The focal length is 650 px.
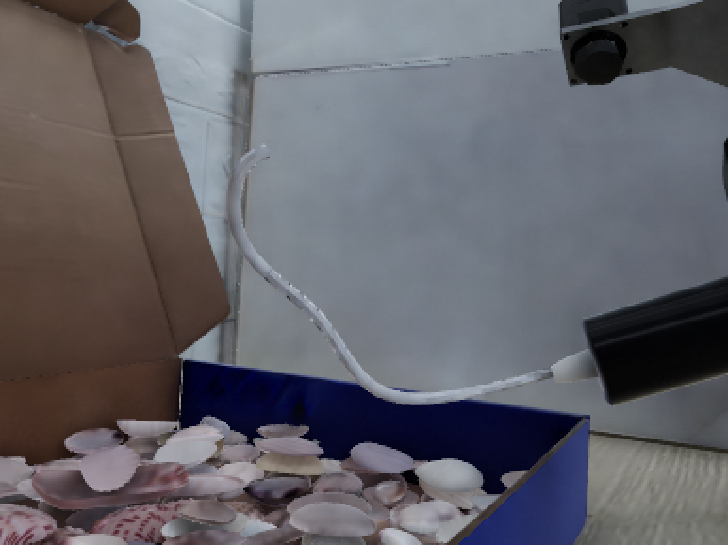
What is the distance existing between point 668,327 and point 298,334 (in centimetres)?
34.3

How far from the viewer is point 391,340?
0.440 meters

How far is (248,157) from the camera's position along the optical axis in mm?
127

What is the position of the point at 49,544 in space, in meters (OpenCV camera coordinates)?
(-0.092, 0.080, 0.205)

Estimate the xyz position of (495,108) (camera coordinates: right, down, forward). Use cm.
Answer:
(8.4, -10.5, 40.7)

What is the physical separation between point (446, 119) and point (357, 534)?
29.2 centimetres

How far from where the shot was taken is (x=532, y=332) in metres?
0.395

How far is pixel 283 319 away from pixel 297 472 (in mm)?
227

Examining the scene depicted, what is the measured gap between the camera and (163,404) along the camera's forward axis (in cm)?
34.3

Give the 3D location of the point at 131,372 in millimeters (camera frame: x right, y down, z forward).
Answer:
(-110, 47, 325)

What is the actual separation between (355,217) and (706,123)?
0.745 ft

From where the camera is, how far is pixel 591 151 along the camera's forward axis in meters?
0.379

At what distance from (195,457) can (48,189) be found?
0.499ft

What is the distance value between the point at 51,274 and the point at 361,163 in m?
0.214

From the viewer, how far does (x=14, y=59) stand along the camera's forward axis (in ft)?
1.131

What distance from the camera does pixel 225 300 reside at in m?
0.372

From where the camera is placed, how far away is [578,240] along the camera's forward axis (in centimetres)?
38.2

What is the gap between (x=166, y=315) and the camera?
1.169 feet
